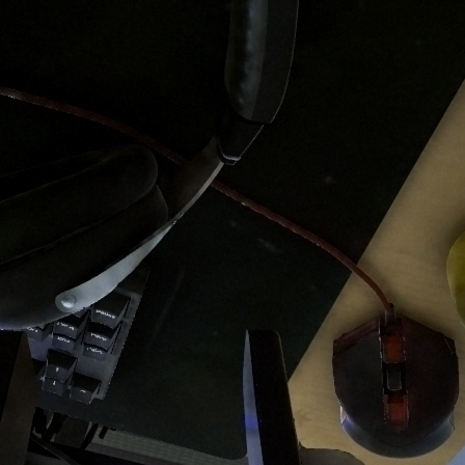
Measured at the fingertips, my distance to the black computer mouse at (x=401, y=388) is 10 inches.
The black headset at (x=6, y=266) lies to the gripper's left.
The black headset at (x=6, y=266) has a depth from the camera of 10 inches.
